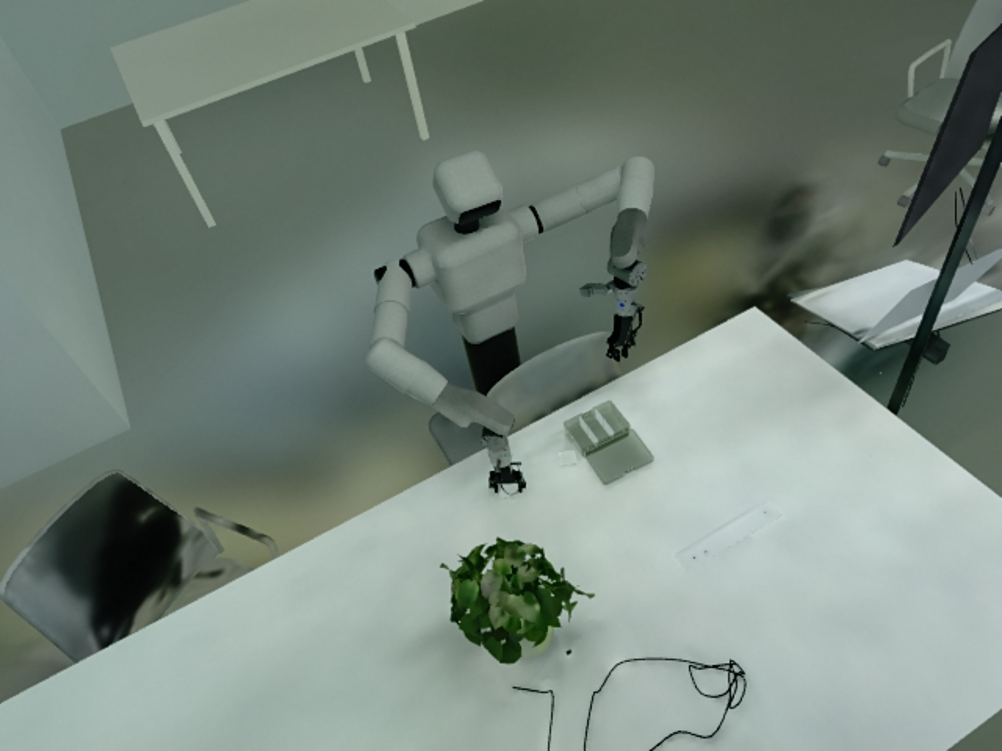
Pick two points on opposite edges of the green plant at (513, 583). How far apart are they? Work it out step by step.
Physical span ≈ 24.6 cm
Edges: (466, 637), (543, 550)
Span in the image = √((543 − 466)² + (637 − 550)²) = 116 px
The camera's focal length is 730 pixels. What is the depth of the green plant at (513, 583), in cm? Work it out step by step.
Distance from the camera = focal length × physical span ÷ span in the image = 730 × 24.6 ÷ 116 = 154.8 cm
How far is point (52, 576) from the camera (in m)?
1.983
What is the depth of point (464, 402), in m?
1.750
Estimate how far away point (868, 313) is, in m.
2.117
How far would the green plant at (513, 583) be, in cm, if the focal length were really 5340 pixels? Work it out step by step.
Distance from the camera = focal length × physical span ÷ span in the image = 5340 × 24.6 ÷ 116 = 1132.4 cm
